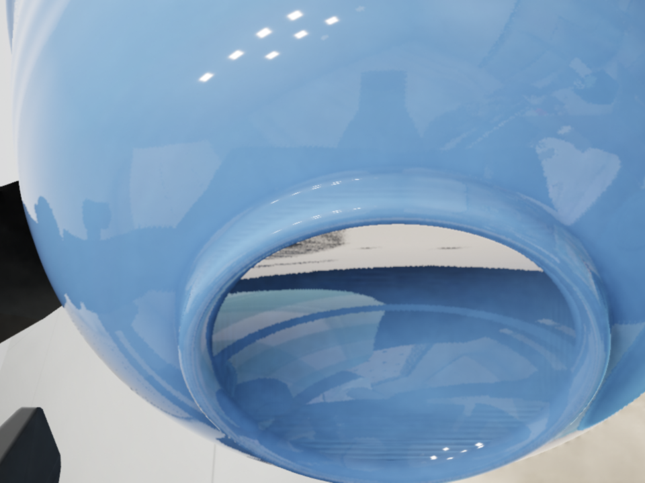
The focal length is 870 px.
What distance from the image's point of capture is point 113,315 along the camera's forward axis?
14.6 cm

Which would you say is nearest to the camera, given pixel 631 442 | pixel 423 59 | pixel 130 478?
pixel 423 59

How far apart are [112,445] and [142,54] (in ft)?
5.885

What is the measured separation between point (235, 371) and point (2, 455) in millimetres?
40

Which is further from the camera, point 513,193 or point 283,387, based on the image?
point 283,387

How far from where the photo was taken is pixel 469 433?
15.2cm

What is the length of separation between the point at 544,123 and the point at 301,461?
0.076 meters

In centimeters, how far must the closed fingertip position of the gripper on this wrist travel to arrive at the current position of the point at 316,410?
2.2

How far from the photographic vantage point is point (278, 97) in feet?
0.384

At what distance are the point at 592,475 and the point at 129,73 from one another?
0.341 metres

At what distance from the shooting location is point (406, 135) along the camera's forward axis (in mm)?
117

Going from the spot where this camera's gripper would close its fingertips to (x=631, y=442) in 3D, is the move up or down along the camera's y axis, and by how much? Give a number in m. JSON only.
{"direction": "down", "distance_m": 0.064}

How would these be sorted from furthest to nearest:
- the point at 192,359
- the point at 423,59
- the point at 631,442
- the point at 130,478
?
the point at 130,478
the point at 631,442
the point at 192,359
the point at 423,59

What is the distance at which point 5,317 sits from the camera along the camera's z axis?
20.11 inches

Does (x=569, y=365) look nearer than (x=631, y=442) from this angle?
Yes

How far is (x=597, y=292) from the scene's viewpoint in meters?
0.126

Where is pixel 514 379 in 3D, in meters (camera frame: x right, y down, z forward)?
(0.032, 0.023, 0.142)

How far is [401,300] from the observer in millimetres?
131

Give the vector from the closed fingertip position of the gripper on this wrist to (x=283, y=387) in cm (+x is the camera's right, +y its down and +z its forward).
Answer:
(-1.2, -0.4, 1.6)

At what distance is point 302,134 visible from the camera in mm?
118

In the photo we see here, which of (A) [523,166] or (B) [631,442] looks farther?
(B) [631,442]

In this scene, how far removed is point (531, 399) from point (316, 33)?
2.85 inches

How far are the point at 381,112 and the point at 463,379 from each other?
2.00 inches

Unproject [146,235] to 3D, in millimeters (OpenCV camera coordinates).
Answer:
(-27, -1, 132)

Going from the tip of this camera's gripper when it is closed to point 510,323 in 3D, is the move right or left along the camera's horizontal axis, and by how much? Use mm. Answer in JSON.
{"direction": "right", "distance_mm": 24}

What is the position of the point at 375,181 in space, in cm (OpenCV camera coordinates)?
(0.7, -0.8, 11.9)

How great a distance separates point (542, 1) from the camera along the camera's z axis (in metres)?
0.114
